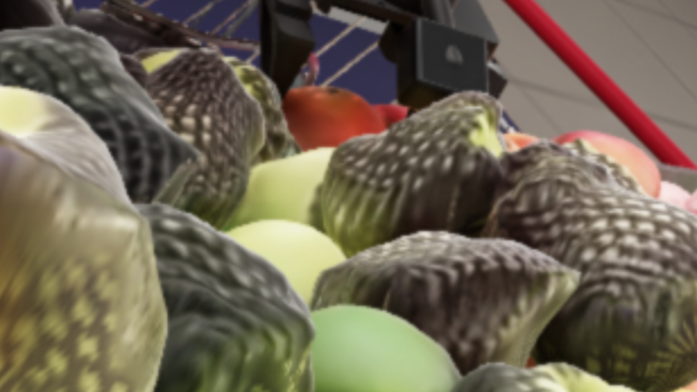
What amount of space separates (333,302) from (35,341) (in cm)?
31.9

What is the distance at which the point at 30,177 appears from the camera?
13.94 inches

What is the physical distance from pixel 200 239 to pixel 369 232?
0.823 ft

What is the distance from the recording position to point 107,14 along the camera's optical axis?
1548 mm

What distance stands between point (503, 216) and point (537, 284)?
0.286 feet

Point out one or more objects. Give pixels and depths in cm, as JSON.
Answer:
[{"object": "shopping cart", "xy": [612, 91], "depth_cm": 193.7}]

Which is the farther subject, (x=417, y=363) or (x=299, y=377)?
(x=417, y=363)

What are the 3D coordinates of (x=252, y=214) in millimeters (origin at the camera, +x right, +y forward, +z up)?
(-44, 808, -8)

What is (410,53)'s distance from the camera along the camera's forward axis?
0.85 meters

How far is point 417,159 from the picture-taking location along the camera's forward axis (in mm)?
746

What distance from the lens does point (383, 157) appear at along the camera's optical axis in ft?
2.50

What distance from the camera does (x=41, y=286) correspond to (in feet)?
1.20

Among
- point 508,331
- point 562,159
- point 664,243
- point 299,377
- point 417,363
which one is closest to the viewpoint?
point 299,377

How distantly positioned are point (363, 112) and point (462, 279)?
33.2cm

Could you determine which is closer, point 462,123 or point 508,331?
point 508,331

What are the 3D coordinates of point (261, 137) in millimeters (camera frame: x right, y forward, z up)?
(-41, 827, 28)

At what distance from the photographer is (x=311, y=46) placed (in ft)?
2.96

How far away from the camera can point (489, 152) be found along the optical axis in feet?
2.45
